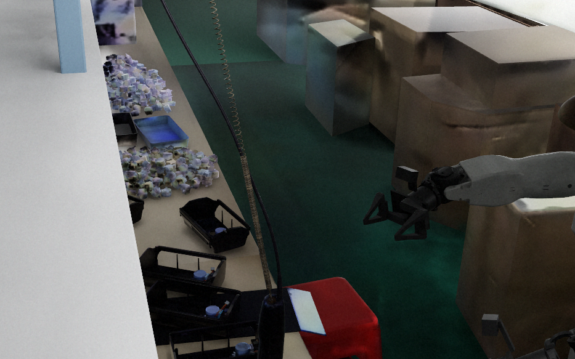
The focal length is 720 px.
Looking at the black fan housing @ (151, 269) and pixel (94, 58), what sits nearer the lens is pixel (94, 58).
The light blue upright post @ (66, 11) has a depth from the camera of 1.0 m.
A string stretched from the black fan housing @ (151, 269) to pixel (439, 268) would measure 1.8 m.
